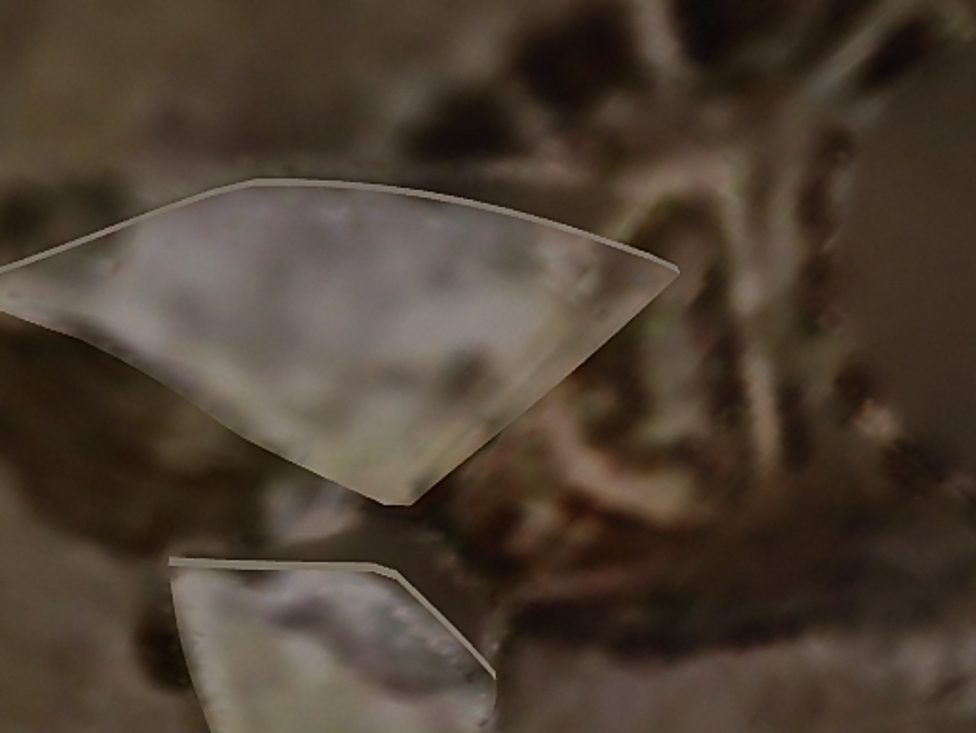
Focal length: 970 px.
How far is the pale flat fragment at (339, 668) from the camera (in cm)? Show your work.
Physical size ≈ 3.4 cm
Endpoints: (186, 664), (495, 673)
Apparent size = √((495 - 186)² + (673 - 664)²) = 309 px
Distance from the camera = focal length · physical size / apparent size = 970 · 3.4 / 309 = 10.7 cm
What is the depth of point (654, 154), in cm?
8.2
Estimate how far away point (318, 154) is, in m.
0.074
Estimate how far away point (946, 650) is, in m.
0.114
